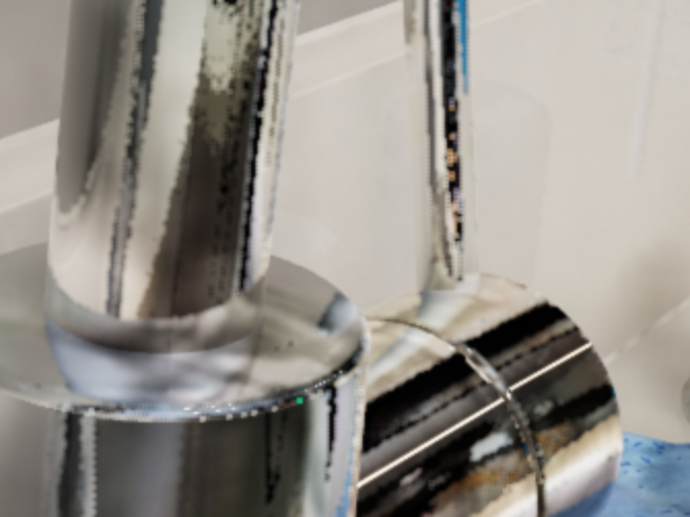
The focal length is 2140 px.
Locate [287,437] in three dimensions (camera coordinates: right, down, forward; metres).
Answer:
(-0.006, 0.020, 0.237)

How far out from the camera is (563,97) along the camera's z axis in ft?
1.483

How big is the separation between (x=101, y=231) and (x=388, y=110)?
0.156 m

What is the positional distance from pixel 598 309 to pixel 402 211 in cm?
11.2

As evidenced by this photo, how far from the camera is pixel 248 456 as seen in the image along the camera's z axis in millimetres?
235

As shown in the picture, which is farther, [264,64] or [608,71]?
[608,71]

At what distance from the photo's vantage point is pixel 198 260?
0.781 ft

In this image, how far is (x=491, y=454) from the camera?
29.7 cm

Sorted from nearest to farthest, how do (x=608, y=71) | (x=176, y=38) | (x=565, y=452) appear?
(x=176, y=38) < (x=565, y=452) < (x=608, y=71)

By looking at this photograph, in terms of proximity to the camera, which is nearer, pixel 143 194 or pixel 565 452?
pixel 143 194

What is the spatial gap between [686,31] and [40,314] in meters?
0.285

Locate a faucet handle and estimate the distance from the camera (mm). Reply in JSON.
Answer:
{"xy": [575, 470], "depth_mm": 314}

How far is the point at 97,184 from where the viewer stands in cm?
23.6

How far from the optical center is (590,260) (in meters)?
0.489

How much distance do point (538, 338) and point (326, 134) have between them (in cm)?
7.0

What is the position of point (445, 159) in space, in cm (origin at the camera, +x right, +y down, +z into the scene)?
(1.5, -1.5, 31.7)

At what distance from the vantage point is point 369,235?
394 millimetres

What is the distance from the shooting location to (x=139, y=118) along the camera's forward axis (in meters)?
0.231
